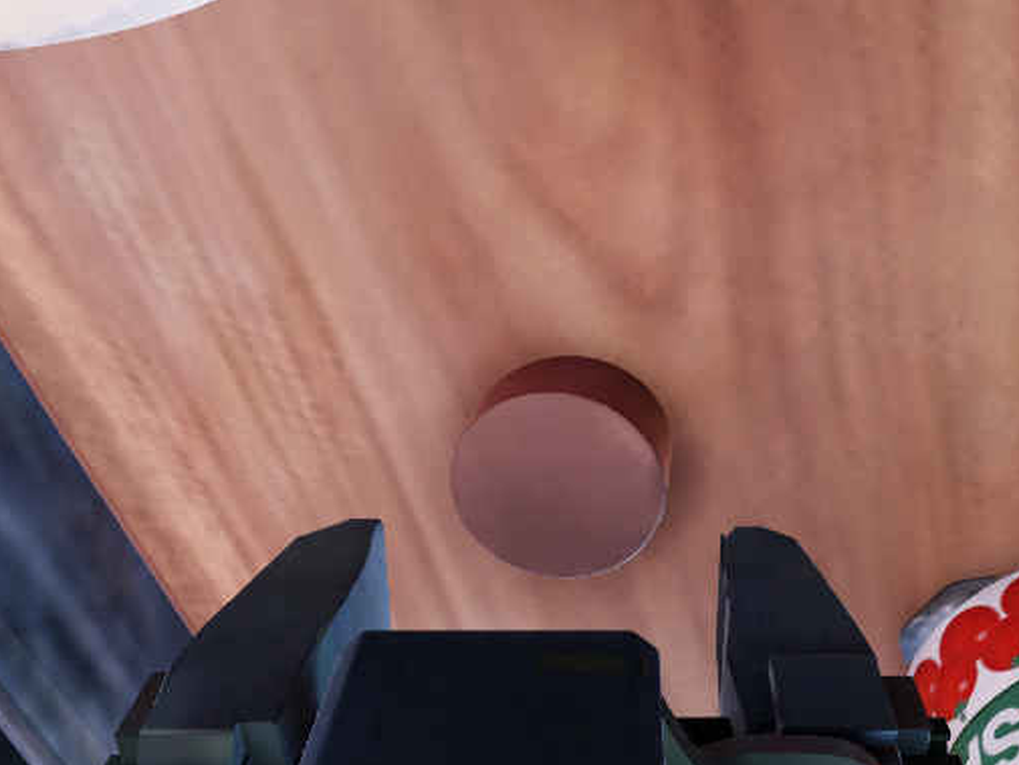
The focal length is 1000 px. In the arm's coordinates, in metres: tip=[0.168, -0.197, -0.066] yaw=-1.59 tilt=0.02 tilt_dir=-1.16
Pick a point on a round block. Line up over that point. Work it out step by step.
Round block: pixel (553, 505)
Spot straight below the gripper: (561, 468)
Gap right in the picture ≈ -0.002 m
Gap up in the picture ≈ -0.008 m
Picture right, in the arm's axes = (cos(yaw), sin(yaw)) = (cos(-1.59), sin(-1.59)) = (-0.019, -1.000)
Picture up, in the arm's axes = (-sin(yaw), cos(yaw)) = (1.000, -0.019)
Move = gap right × picture right + gap up × picture up = -0.002 × (-0.019, -1.000) + (-0.008) × (1.000, -0.019) = (-0.008, 0.002) m
Goal = tip + move = (0.168, -0.197) + (-0.008, 0.002) = (0.160, -0.195) m
Distance to move = √((-0.008)² + 0.002²) = 0.008 m
Lined up before moving (within 0.02 m)? 0.008 < 0.02, so yes
